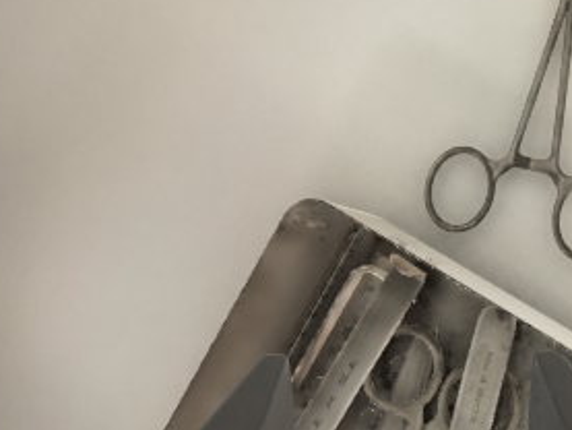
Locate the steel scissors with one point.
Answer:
[389,422]

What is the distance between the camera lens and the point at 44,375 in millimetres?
354

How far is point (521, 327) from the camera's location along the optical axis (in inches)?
11.16

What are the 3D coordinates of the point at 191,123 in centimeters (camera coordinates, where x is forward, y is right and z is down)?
(33.9, -3.4, -3.4)

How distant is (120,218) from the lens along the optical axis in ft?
1.138

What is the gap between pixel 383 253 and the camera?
0.303 metres

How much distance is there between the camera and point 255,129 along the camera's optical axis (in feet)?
1.078

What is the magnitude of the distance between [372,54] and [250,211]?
7.1cm

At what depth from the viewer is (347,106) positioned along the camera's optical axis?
0.316 meters

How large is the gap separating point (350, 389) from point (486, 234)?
0.219ft

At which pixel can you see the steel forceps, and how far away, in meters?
(564, 187), 0.281 meters

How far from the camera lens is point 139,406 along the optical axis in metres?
0.337

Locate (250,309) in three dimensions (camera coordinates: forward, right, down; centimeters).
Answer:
(27.1, -1.0, 2.7)

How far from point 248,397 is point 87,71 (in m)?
0.283

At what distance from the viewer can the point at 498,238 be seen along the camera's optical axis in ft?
0.957

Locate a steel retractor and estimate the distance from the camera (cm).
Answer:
(335, 395), 29.1 cm
